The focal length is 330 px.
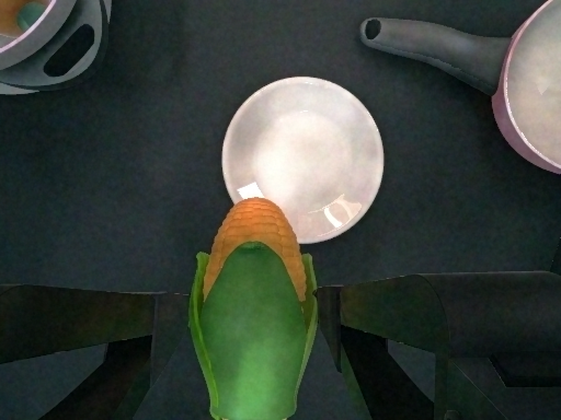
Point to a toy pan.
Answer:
(530, 76)

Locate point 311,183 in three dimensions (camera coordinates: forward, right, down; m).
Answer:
(0.204, 0.020, -0.017)

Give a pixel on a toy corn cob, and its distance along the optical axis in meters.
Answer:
(255, 324), 0.096 meters

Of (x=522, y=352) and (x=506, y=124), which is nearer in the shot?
(x=522, y=352)

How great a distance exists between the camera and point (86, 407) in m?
0.075

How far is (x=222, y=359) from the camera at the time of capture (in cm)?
9.9

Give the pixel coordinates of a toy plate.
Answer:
(294, 165)

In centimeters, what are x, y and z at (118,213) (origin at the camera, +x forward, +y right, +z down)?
(19.3, -9.5, 0.2)

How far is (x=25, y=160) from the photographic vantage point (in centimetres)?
18.3

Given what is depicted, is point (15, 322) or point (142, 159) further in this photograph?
point (142, 159)

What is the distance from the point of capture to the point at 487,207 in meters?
0.227

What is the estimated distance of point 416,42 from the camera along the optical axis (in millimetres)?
191

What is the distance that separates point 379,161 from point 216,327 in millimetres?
146

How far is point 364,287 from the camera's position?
0.238ft

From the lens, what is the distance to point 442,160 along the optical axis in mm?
219

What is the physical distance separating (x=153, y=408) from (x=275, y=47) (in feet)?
0.777

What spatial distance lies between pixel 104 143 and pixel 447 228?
22.5 cm

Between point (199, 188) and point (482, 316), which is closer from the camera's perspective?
point (482, 316)

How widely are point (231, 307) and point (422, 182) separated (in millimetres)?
170

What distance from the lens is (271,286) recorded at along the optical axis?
99 mm
